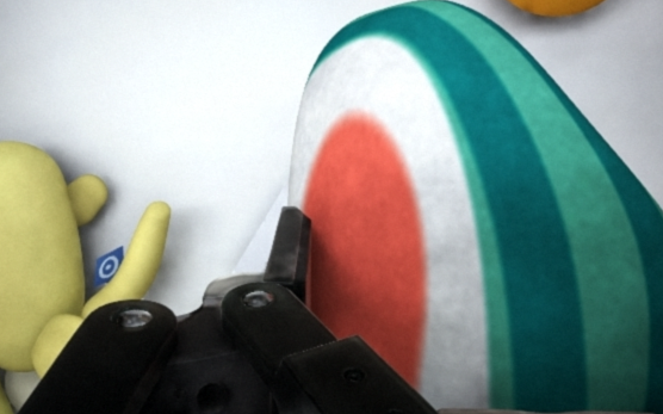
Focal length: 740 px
Looking through the camera, the surface at (x=607, y=18) is about 304 millimeters away.
The surface at (x=648, y=351) lies at a distance from the surface at (x=85, y=261) of about 250 millimeters.
In the comparison between the surface at (x=363, y=362) and the surface at (x=68, y=32), the closer to the camera is the surface at (x=363, y=362).
